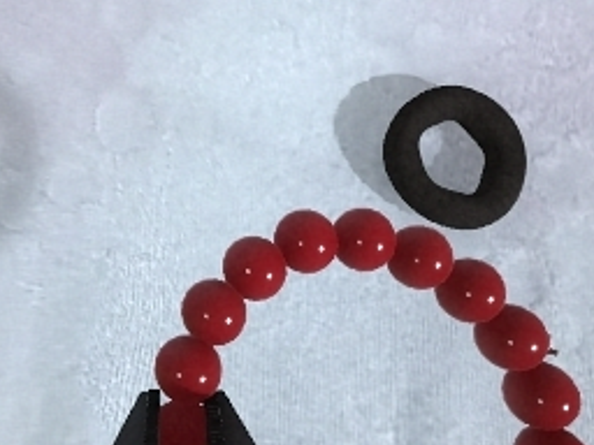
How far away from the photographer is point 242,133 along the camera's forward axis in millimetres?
198

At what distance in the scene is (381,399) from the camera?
194mm

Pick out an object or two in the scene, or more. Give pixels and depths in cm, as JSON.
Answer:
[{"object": "dark hair tie", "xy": [404, 126], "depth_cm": 19.0}]

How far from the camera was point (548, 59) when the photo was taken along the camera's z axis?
216 millimetres

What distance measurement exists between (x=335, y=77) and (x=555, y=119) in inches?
3.02

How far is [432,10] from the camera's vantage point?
0.21 metres

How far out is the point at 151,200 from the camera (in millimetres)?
188

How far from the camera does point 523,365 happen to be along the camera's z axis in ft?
0.30

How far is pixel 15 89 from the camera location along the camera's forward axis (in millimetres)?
175

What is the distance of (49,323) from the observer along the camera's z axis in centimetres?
16.9

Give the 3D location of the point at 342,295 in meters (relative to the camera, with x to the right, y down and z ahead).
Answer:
(0.012, 0.023, 0.197)

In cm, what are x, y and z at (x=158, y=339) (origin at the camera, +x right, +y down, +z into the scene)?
(-4.7, 3.8, 18.1)
